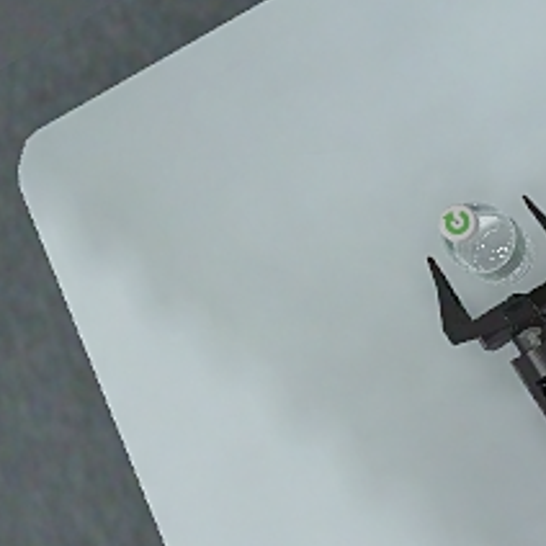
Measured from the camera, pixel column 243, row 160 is 5.3 feet away.
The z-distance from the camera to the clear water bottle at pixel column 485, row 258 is 4.4 feet.
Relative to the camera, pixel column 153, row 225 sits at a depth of 5.3 feet.
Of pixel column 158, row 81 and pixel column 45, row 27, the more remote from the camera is pixel column 45, row 27.
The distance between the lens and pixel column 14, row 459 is 8.0 feet.
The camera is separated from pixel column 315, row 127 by 5.2 feet.
